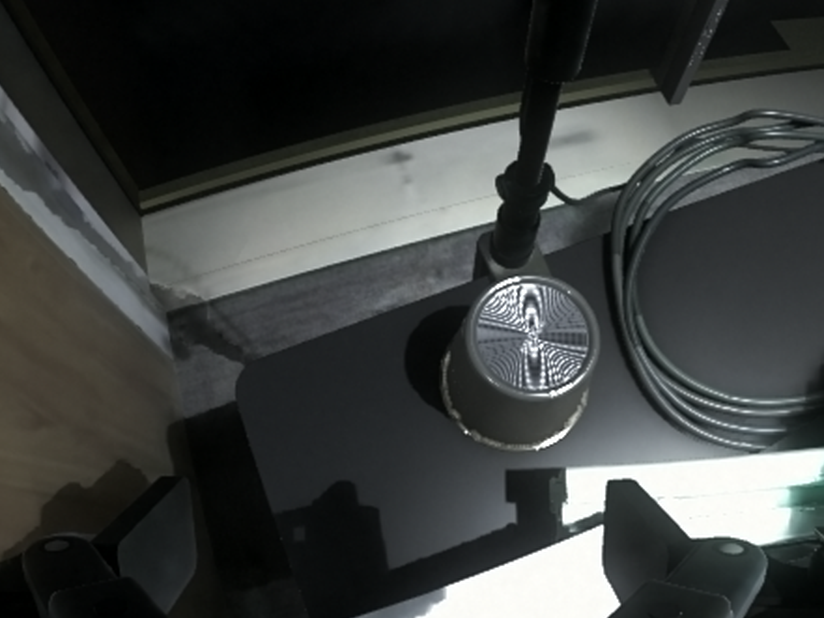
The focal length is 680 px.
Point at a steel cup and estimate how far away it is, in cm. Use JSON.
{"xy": [522, 381], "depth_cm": 26.1}
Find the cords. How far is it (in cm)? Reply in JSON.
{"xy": [626, 191], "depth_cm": 34.9}
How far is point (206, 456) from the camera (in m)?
1.058
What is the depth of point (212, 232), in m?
1.199
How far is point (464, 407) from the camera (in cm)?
30.0
